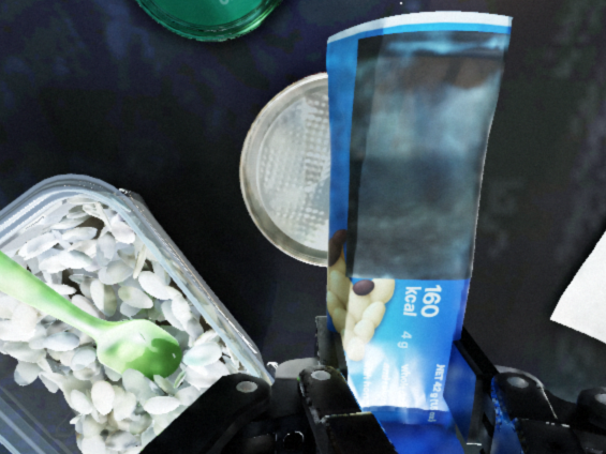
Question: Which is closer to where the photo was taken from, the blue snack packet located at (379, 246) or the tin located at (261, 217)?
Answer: the blue snack packet

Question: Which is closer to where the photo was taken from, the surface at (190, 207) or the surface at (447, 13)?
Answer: the surface at (447, 13)

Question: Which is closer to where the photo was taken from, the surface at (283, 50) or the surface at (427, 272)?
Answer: the surface at (427, 272)

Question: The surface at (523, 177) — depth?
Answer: 279 mm

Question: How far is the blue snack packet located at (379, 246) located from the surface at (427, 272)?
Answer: 16 mm

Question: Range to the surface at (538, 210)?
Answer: 285 mm

